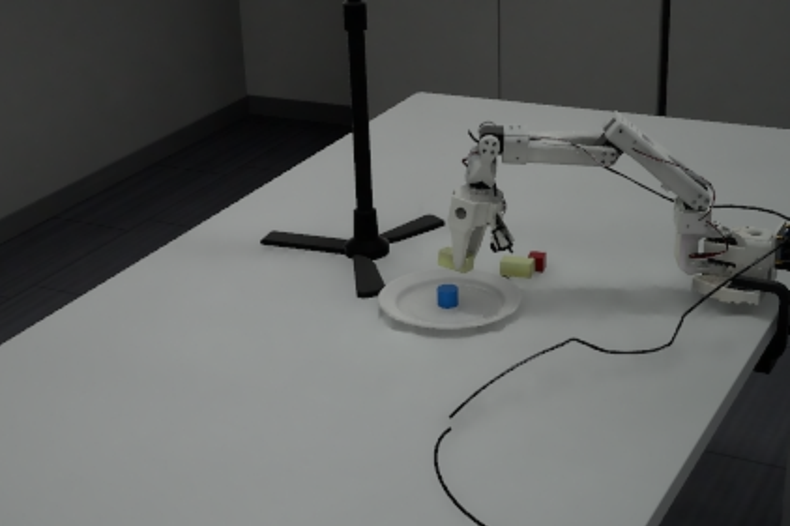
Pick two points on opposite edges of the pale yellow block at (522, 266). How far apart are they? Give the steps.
Actual span ~ 4.4 cm
Edges: (499, 265), (535, 268)
Apparent span = sqrt((535 - 499)**2 + (268 - 265)**2) = 36 px
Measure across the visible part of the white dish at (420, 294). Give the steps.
Actual span ~ 17.2 cm
Edges: (378, 298), (522, 298)
Apparent span = 522 - 378 = 144 px
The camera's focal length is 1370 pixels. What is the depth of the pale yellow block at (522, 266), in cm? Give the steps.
Distance = focal length * actual span / apparent span = 1370 * 4.4 / 36 = 167.4 cm
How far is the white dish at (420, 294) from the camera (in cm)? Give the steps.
Distance = focal length * actual span / apparent span = 1370 * 17.2 / 144 = 163.6 cm
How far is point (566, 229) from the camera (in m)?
1.857
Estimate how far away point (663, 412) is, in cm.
139.5
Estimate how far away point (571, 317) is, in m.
1.609
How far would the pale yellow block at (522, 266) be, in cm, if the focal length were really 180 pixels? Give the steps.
Distance = focal length * actual span / apparent span = 180 * 4.4 / 36 = 22.0 cm
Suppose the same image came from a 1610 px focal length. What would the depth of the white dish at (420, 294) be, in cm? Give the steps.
Distance = focal length * actual span / apparent span = 1610 * 17.2 / 144 = 192.3 cm
